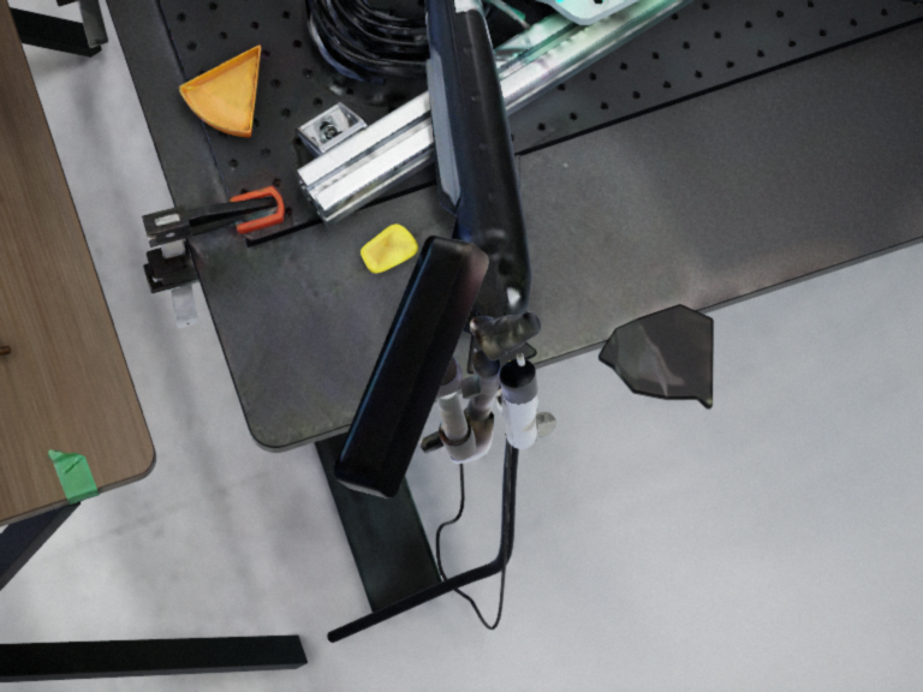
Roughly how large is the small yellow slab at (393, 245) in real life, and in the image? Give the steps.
True size ≈ 4.1 cm
Edges: (365, 263), (410, 235)
Size in the image = sqrt((410 - 365)^2 + (263 - 235)^2) = 53 px
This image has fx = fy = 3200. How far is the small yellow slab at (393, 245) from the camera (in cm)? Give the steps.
Depth = focal length * true size / size in the image = 3200 * 4.1 / 53 = 247.5 cm
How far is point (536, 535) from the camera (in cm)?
306.4
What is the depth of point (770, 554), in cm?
305.5
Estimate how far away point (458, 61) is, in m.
2.346
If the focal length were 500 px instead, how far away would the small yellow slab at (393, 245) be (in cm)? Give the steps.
Depth = focal length * true size / size in the image = 500 * 4.1 / 53 = 38.7 cm
